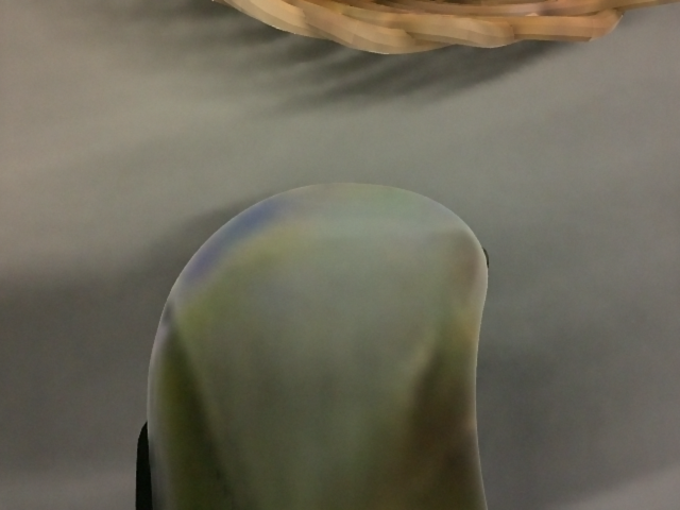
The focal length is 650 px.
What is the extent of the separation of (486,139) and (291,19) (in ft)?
0.265

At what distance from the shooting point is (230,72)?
16.2 centimetres

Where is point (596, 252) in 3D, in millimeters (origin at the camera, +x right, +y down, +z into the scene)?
(67, -1, 169)

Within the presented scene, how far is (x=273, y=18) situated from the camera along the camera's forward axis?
9.9cm

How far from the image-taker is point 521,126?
0.169 m

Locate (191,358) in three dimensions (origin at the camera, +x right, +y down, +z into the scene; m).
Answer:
(-0.017, 0.012, 0.074)

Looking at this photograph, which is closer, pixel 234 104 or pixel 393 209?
pixel 393 209

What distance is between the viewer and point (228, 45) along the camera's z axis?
0.162 m

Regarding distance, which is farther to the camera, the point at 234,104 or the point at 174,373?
the point at 234,104

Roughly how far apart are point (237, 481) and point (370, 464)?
1.4 centimetres

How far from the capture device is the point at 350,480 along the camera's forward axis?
0.225ft

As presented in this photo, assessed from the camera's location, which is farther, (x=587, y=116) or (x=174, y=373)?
(x=587, y=116)

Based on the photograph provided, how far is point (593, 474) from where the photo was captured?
166 millimetres

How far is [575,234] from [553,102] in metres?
0.035

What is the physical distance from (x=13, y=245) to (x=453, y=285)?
0.393 feet

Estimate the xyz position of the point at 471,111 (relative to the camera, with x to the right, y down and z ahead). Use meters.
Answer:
(0.034, -0.037, 0.168)

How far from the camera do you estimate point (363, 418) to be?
7.0 cm

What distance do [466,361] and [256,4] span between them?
59mm

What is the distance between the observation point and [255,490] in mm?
67

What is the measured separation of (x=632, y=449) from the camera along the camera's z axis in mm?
168

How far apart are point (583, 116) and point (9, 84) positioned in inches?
5.68
